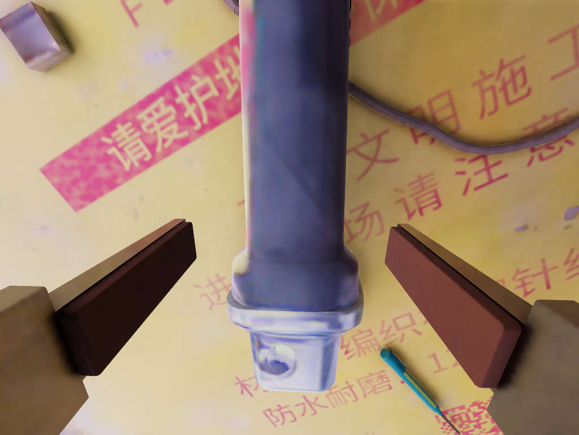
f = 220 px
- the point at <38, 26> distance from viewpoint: 0.141 m
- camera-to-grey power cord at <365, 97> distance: 0.153 m
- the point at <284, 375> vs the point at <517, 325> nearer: The point at <517, 325>
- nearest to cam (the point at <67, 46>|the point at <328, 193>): The point at <328, 193>
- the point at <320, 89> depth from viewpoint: 0.097 m
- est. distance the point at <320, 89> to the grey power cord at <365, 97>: 0.072 m
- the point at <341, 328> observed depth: 0.107 m
